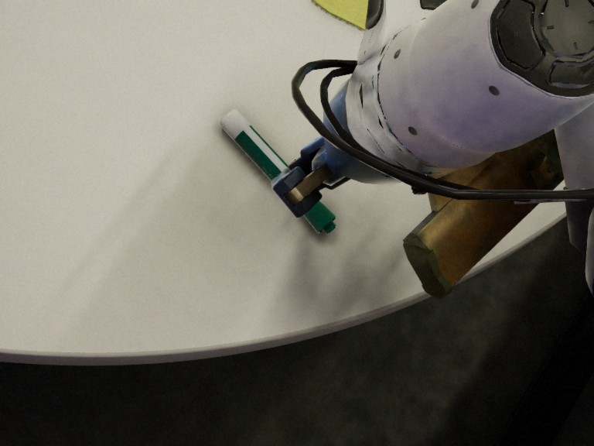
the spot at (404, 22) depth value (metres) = 0.71
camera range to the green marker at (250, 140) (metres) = 0.92
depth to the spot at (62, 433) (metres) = 1.55
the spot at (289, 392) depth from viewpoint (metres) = 1.63
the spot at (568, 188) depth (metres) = 0.68
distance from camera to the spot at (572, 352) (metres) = 1.68
